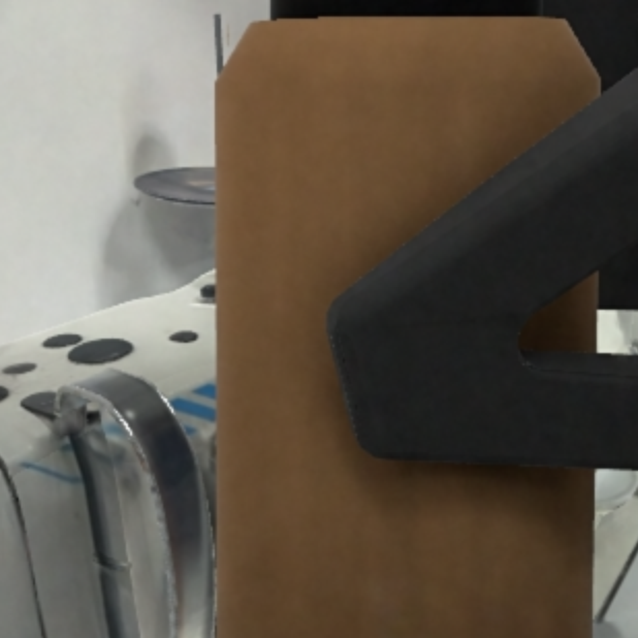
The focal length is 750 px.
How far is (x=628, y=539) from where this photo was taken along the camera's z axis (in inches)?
18.65

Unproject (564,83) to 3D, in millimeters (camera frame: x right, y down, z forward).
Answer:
(23, -22, 67)

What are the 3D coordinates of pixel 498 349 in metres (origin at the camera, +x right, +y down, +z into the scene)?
(0.015, 0.003, 0.062)

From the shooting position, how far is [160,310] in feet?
0.838

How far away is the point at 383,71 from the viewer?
6.4 cm

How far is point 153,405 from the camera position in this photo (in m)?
0.170

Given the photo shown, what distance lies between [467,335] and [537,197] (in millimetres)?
13

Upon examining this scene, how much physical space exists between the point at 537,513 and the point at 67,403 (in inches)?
5.13

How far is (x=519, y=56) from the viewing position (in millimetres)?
65

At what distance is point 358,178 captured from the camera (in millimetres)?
66

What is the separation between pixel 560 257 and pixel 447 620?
1.58 inches

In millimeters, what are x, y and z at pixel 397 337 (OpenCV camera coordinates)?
(7, 1, 61)

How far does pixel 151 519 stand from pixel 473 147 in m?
0.149

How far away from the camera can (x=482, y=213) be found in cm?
5.9

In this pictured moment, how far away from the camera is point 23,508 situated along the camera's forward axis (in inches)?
6.87

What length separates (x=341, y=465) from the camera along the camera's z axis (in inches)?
2.90
